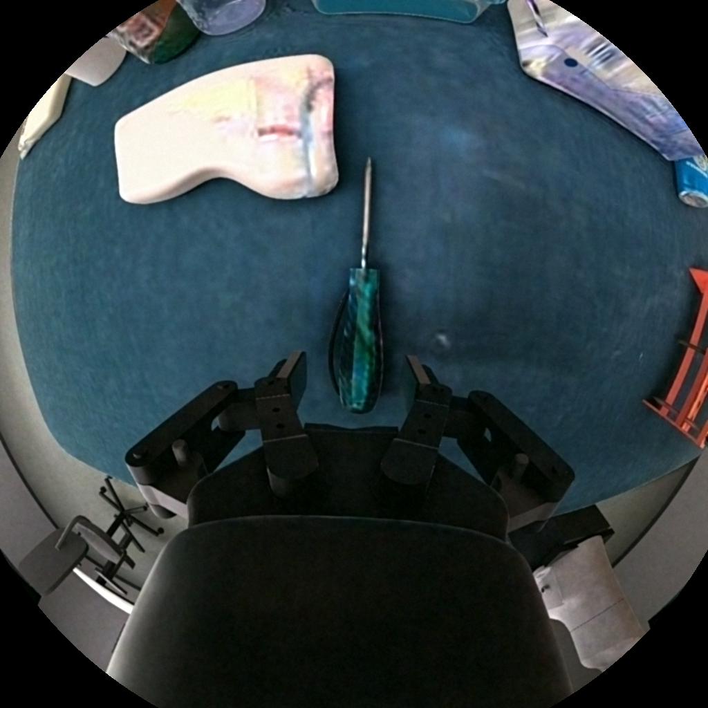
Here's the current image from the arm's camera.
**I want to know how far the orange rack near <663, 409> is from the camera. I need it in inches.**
6.7

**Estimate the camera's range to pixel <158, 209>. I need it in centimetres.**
14.9

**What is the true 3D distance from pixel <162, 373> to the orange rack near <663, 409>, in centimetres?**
51.7

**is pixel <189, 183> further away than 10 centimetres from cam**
Yes.

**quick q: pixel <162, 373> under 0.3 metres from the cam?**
Yes.

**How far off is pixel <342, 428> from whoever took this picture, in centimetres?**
8.8

